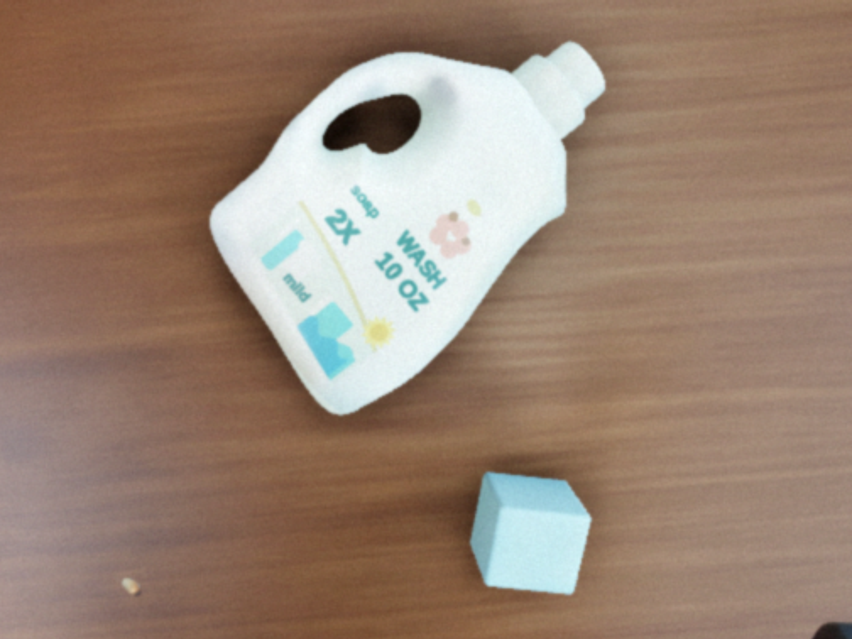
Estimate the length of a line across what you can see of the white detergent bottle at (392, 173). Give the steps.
True span ≈ 5.7 cm
Endpoints: (312, 101), (501, 271)
Span in the image = √((501 − 312)² + (271 − 101)²) = 254 px
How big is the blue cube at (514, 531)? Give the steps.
True span ≈ 3.1 cm
Endpoints: (473, 527), (586, 539)
Span in the image = √((586 − 473)² + (539 − 527)²) = 114 px
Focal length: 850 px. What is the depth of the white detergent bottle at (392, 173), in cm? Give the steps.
Distance = focal length × true span ÷ span in the image = 850 × 5.7 ÷ 254 = 19.1 cm
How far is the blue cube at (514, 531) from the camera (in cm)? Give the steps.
Distance = focal length × true span ÷ span in the image = 850 × 3.1 ÷ 114 = 23.1 cm
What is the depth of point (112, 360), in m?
0.226
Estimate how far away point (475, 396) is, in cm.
23.1
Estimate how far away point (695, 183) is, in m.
0.216
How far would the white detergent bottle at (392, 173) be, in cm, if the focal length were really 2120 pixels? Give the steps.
Distance = focal length × true span ÷ span in the image = 2120 × 5.7 ÷ 254 = 47.6 cm
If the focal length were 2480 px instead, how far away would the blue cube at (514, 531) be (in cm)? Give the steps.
Distance = focal length × true span ÷ span in the image = 2480 × 3.1 ÷ 114 = 67.4 cm
